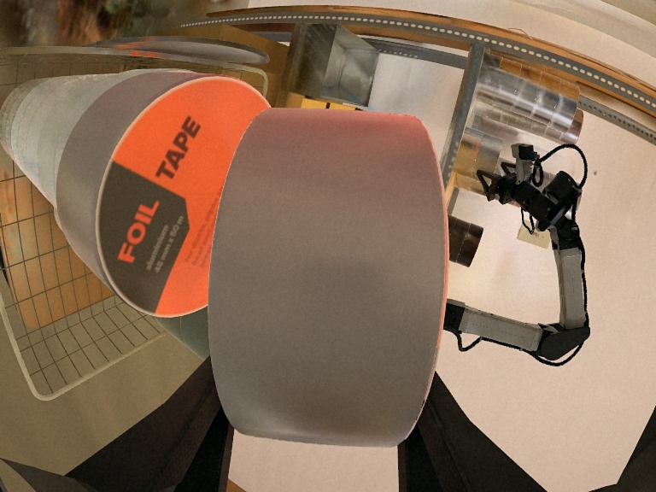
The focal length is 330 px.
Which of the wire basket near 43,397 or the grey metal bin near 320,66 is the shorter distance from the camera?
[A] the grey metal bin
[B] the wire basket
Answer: [B]
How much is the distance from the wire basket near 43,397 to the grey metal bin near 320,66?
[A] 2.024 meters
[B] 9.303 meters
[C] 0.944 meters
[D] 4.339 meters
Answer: [C]
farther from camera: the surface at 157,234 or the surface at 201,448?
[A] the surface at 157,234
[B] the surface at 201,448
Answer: [A]
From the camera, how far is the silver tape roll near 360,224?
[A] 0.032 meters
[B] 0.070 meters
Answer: [B]
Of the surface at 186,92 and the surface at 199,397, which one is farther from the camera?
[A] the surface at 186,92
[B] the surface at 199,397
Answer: [A]
